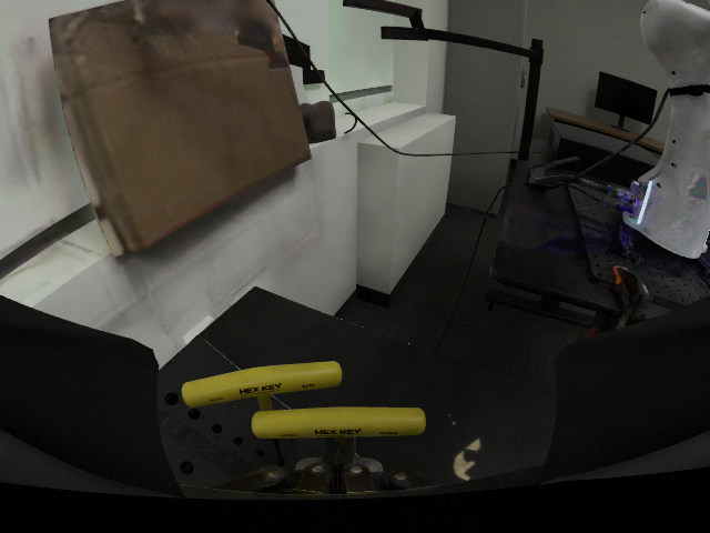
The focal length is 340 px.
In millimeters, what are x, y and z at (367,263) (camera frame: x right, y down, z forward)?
(52, -11, 1405)

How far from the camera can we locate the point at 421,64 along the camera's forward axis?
160.0cm

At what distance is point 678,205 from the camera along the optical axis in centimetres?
34.6

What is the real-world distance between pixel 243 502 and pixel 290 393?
289mm

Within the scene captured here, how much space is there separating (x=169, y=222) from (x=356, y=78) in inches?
47.24

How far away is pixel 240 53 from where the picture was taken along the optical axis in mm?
586

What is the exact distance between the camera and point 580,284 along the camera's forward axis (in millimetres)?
391

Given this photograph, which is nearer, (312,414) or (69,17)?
(312,414)

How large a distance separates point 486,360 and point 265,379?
49.03 inches

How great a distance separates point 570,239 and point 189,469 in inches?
23.32

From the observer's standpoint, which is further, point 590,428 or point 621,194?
point 621,194

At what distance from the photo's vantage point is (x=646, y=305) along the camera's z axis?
11.81 inches

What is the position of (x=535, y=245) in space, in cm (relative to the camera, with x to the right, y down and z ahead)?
(27.5, -3.1, 47.2)

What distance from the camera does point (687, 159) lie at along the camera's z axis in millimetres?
313

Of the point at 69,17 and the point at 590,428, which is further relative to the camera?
the point at 69,17

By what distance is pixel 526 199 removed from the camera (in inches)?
24.43

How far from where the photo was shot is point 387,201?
121.1 centimetres

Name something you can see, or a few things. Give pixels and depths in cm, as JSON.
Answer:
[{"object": "brown carton", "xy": [224, 87], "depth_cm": 56.0}]
